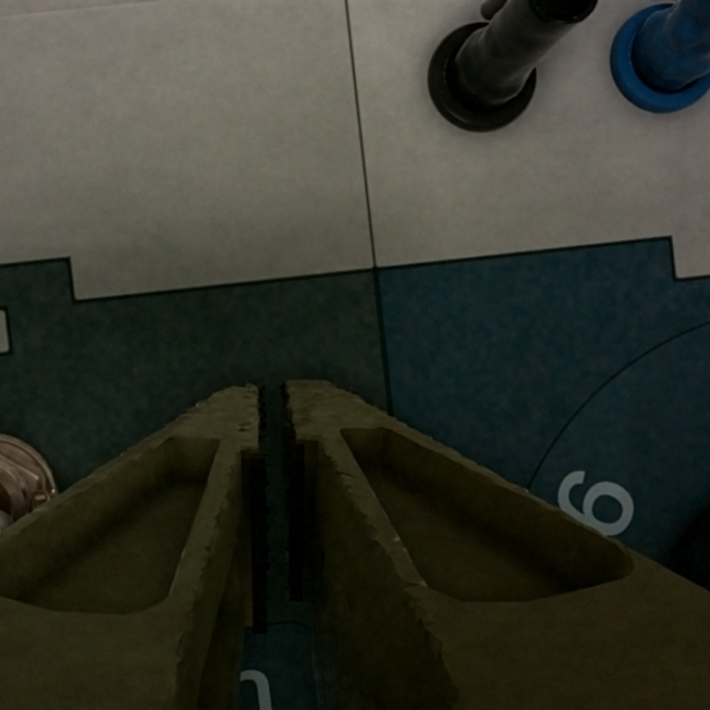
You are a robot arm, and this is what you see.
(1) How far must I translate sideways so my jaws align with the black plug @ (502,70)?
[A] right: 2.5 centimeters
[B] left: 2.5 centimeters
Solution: [A] right: 2.5 centimeters
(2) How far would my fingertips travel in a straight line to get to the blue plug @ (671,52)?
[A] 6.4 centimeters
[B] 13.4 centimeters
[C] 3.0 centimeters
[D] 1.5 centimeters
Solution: [A] 6.4 centimeters
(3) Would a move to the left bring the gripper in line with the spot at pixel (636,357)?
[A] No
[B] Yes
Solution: [A] No
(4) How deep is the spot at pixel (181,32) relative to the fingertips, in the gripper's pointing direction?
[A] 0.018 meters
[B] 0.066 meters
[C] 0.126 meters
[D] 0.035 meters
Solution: [D] 0.035 meters
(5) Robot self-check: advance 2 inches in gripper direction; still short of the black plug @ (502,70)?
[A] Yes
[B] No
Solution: [B] No
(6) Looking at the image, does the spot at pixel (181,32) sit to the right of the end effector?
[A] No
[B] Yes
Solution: [A] No
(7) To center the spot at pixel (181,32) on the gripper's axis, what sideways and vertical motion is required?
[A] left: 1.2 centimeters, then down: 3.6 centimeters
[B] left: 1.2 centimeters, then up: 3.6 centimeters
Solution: [B] left: 1.2 centimeters, then up: 3.6 centimeters
